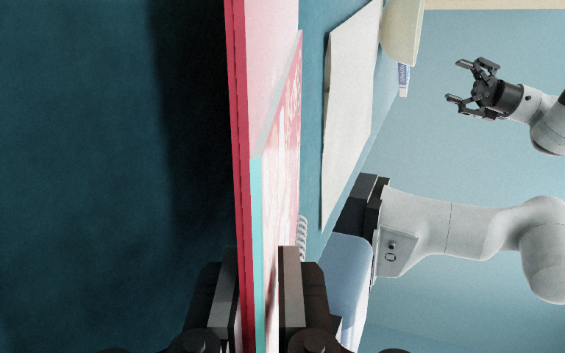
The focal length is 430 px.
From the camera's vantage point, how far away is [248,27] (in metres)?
0.088

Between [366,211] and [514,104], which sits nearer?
[366,211]

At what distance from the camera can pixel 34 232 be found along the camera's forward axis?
11.8 centimetres

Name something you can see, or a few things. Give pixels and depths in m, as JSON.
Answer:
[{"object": "toothpaste box", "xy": [404, 88], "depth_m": 1.155}, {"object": "placemat", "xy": [341, 98], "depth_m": 0.454}]

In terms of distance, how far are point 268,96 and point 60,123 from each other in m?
0.059

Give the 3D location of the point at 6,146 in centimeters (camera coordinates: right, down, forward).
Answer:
(-6.8, -0.7, 10.7)

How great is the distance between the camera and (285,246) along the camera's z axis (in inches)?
5.33

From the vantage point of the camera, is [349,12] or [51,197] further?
[349,12]

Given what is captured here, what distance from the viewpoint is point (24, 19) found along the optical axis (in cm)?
10.7

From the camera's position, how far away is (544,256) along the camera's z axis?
769 mm

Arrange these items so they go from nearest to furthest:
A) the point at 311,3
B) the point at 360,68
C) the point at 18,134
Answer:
the point at 18,134, the point at 311,3, the point at 360,68

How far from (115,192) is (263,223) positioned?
0.224 feet

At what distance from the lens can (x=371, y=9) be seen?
1.745ft

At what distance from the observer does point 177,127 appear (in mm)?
178

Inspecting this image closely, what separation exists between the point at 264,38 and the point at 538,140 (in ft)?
3.584

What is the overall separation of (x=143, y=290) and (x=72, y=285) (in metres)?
0.040

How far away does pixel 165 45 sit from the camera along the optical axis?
0.162 meters

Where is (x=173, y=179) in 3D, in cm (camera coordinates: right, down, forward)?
(-4.5, 0.1, 18.1)
